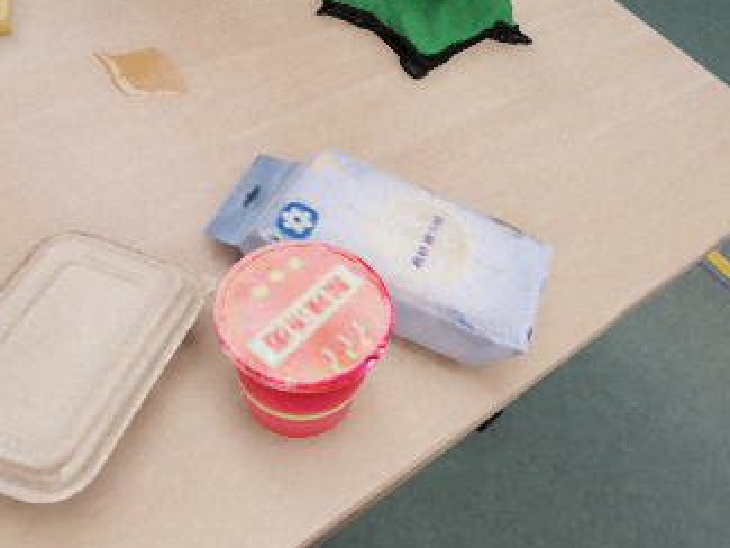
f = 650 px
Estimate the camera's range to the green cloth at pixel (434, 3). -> 770mm
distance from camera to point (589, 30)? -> 833mm
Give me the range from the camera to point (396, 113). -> 685mm
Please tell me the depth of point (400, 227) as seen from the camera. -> 500mm
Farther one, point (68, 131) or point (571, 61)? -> point (571, 61)
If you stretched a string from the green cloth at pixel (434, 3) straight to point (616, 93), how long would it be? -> 236mm
